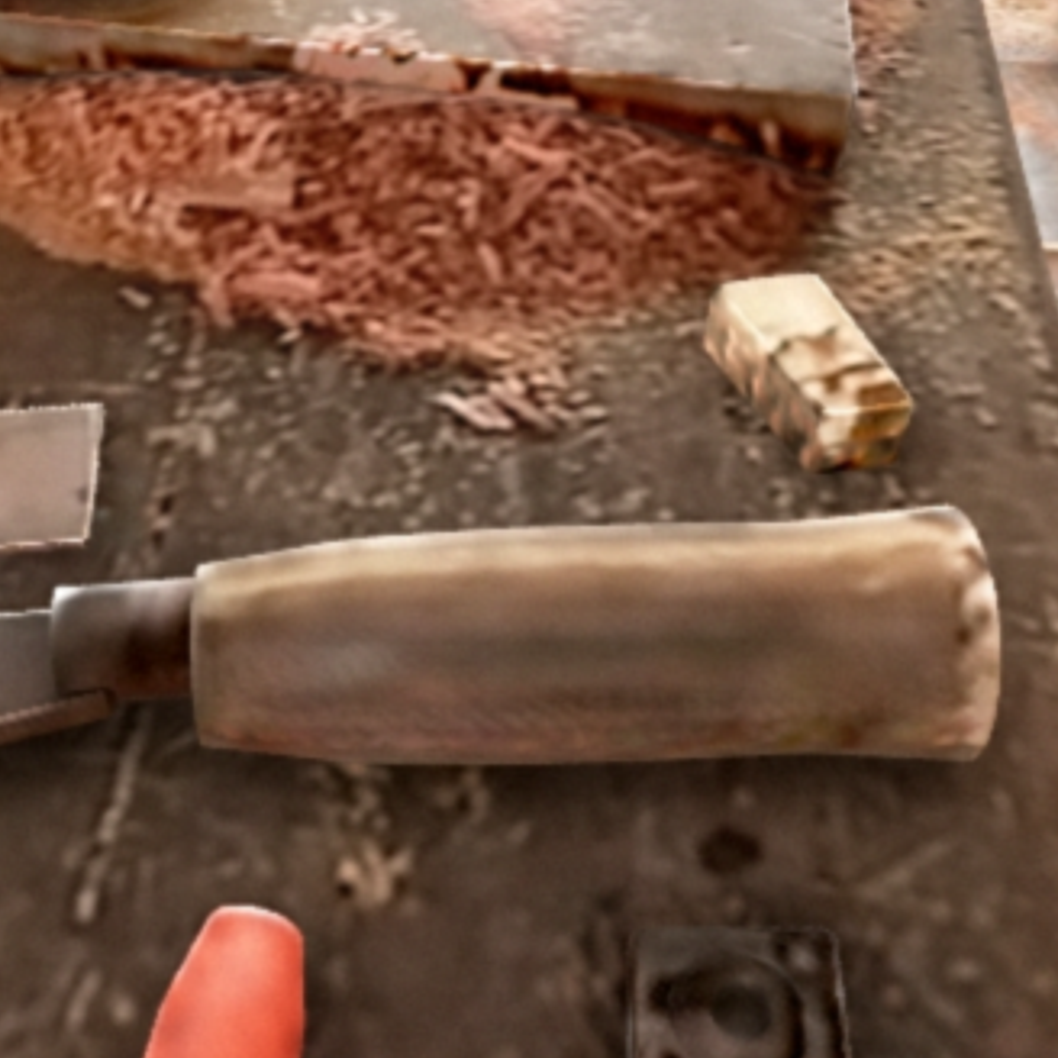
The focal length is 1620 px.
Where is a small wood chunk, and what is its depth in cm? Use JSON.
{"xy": [866, 404], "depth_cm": 31.1}
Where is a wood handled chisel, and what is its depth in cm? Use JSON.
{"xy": [698, 595], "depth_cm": 25.0}
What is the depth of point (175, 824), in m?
0.267
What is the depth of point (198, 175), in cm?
38.0
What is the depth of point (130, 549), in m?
0.310
